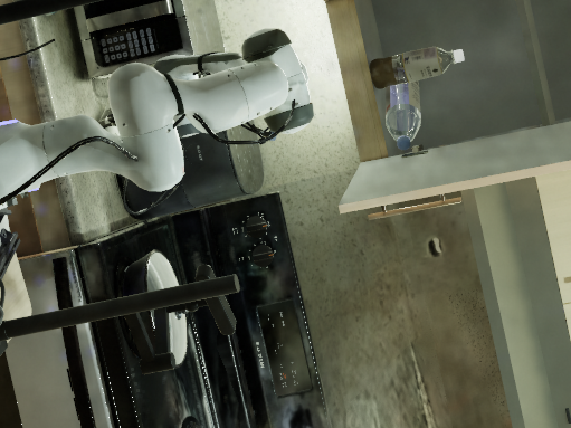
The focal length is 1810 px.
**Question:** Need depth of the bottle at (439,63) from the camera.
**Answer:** about 414 centimetres

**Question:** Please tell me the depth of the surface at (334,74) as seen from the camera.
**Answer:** about 447 centimetres

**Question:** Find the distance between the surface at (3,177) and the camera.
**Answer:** about 346 centimetres

